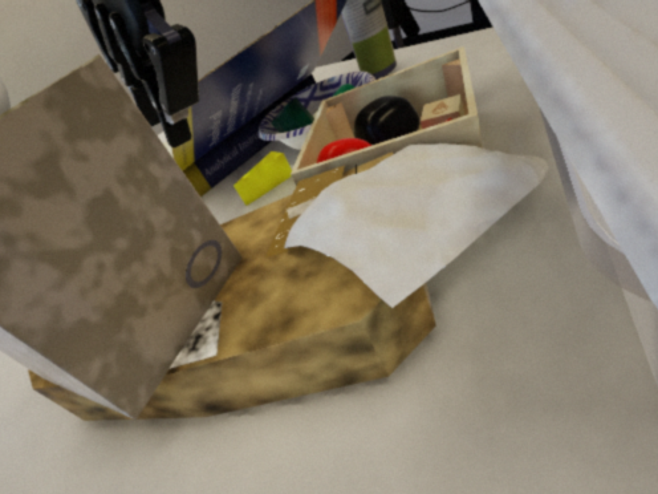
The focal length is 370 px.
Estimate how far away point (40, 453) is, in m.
0.284
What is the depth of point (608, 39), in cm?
11.3
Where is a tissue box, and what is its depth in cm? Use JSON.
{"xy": [70, 170], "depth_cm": 15.9}
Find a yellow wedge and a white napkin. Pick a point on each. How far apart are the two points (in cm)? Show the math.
Yellow wedge: pixel (262, 178), depth ≈ 41.2 cm
White napkin: pixel (386, 202), depth ≈ 20.2 cm
Difference in the image plane ≈ 9.7 cm
Depth difference = 41.2 - 20.2 = 21.0 cm
Distance = √(difference in the image plane² + depth difference²) = √(9.7² + 21.0²) = 23.1 cm
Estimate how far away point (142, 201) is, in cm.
18.6
